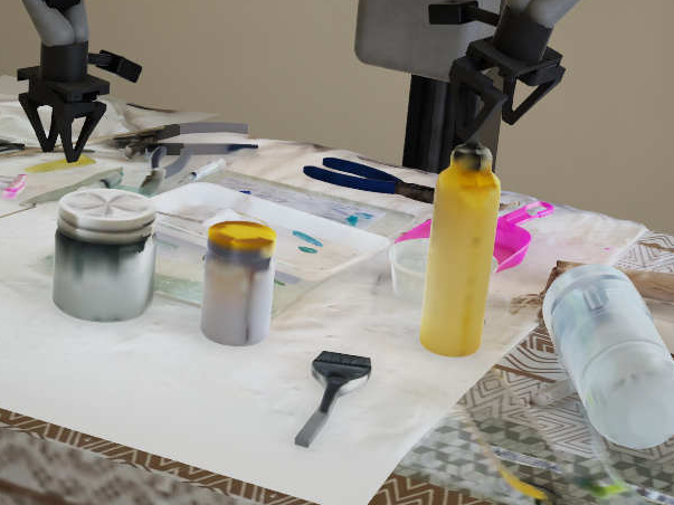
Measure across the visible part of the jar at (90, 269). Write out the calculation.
Real size ≈ 10.0 cm
Opposite edges: (53, 267), (155, 273)
Size in pixels = √((155 − 53)² + (273 − 267)²) = 102 px
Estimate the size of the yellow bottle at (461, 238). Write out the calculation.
Real size ≈ 20.3 cm
Opposite edges: (447, 356), (472, 155)
Size in pixels = √((472 − 447)² + (356 − 155)²) = 203 px
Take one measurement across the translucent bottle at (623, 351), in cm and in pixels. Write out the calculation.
Real size ≈ 9.0 cm
Opposite edges: (571, 378), (659, 334)
Size in pixels = √((659 − 571)² + (378 − 334)²) = 98 px
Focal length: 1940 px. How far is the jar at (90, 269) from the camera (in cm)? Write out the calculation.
Distance from the camera = focal length × real size ÷ size in pixels = 1940 × 10.0 ÷ 102 = 190.2 cm
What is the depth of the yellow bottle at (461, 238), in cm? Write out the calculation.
Distance from the camera = focal length × real size ÷ size in pixels = 1940 × 20.3 ÷ 203 = 194.0 cm
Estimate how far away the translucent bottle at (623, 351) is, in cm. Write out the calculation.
Distance from the camera = focal length × real size ÷ size in pixels = 1940 × 9.0 ÷ 98 = 178.2 cm
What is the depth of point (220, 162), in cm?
238.2
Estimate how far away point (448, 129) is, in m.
2.591
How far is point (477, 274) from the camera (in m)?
1.873
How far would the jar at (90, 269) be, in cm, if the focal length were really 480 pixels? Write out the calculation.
Distance from the camera = focal length × real size ÷ size in pixels = 480 × 10.0 ÷ 102 = 47.1 cm
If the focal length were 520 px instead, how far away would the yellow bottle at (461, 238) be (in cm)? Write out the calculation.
Distance from the camera = focal length × real size ÷ size in pixels = 520 × 20.3 ÷ 203 = 52.0 cm
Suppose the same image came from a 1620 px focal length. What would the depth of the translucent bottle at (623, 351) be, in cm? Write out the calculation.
Distance from the camera = focal length × real size ÷ size in pixels = 1620 × 9.0 ÷ 98 = 148.8 cm
